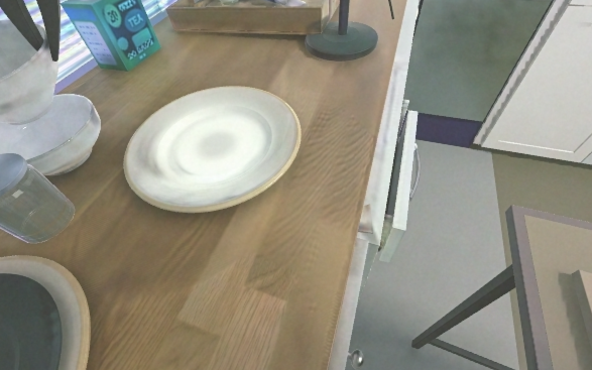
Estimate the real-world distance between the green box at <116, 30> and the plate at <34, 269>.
19 in.

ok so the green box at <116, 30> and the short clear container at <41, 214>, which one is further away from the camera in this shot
The green box.

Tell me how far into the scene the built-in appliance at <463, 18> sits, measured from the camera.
47 in.

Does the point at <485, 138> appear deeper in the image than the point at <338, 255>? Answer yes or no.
Yes.

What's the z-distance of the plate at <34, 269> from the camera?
12 in.

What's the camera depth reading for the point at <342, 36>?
23 in.

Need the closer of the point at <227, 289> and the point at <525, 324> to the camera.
The point at <227, 289>.

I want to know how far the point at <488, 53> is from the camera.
50 in.

